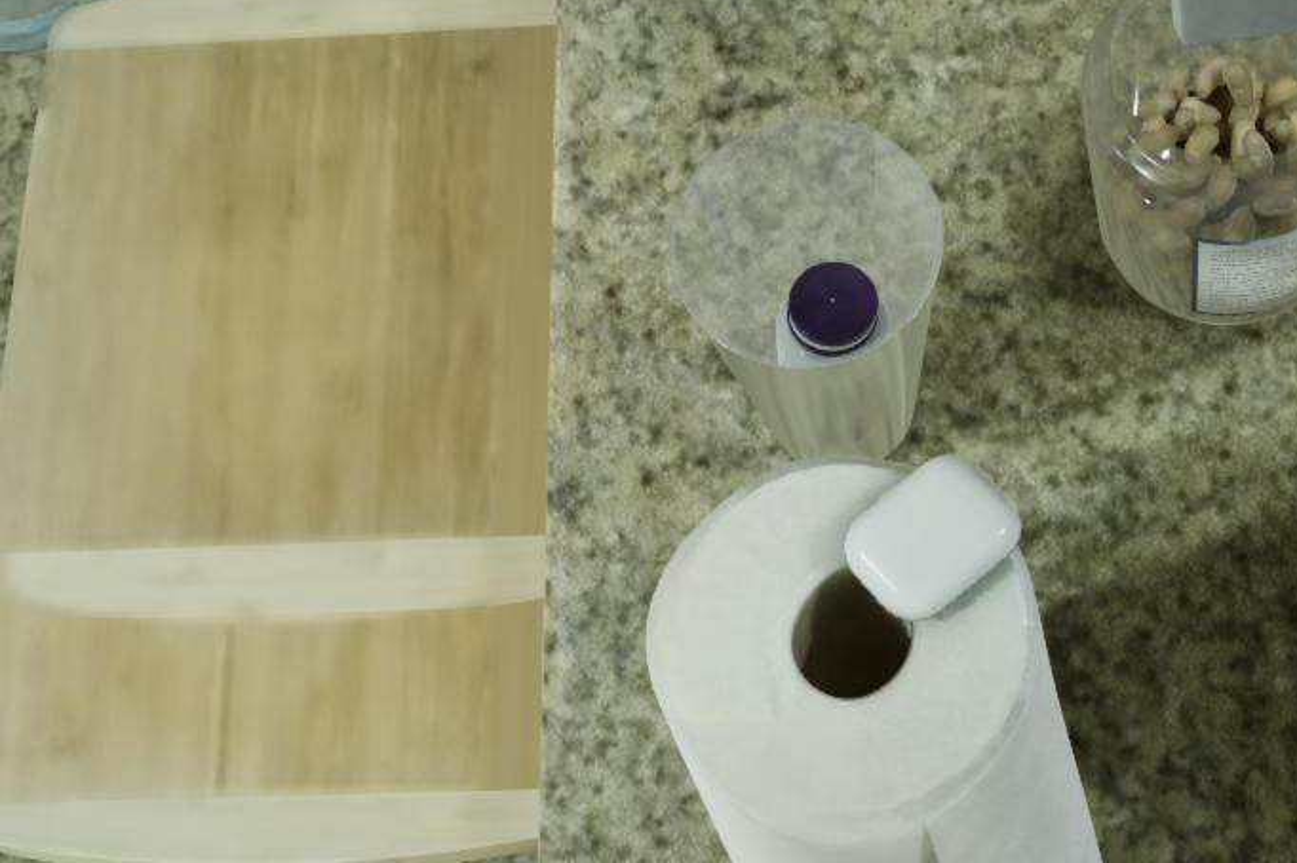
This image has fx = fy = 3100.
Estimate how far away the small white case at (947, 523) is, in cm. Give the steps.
Real size ~ 6.0 cm
Endpoints: (867, 591), (996, 483)
Size in the image = sqrt((996 - 867)**2 + (591 - 483)**2) = 168 px
Distance from the camera = focal length * real size / size in the image = 3100 * 6.0 / 168 = 110.7 cm
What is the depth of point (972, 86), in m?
1.490
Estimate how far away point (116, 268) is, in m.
1.610
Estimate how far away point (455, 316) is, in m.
1.578
